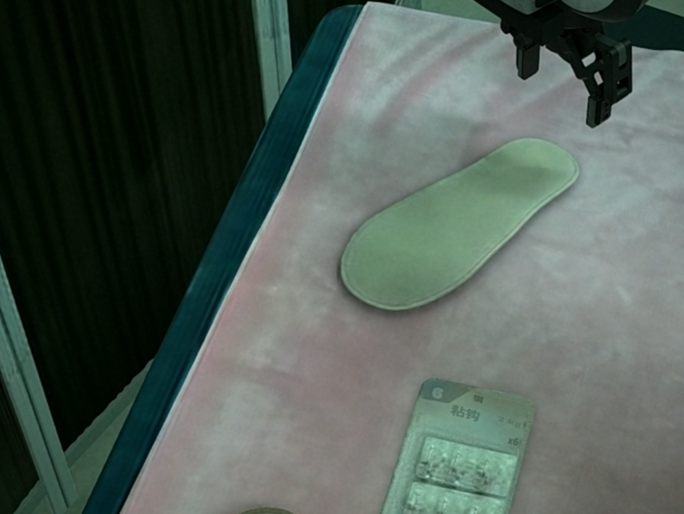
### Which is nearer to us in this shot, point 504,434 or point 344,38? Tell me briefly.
Closer: point 504,434

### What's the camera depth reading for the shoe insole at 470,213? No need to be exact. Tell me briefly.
137 cm from the camera.

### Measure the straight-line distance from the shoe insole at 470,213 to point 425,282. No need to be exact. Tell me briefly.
About 10 cm, straight-line.

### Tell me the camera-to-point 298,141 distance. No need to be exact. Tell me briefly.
That's 146 cm.

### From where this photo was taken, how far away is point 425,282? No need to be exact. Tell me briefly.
Its depth is about 132 cm.

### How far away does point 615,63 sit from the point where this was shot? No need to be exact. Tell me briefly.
Approximately 127 cm.

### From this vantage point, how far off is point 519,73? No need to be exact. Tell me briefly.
It's 140 cm away.

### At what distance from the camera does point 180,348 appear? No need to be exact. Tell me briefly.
Point 180,348 sits about 130 cm away.

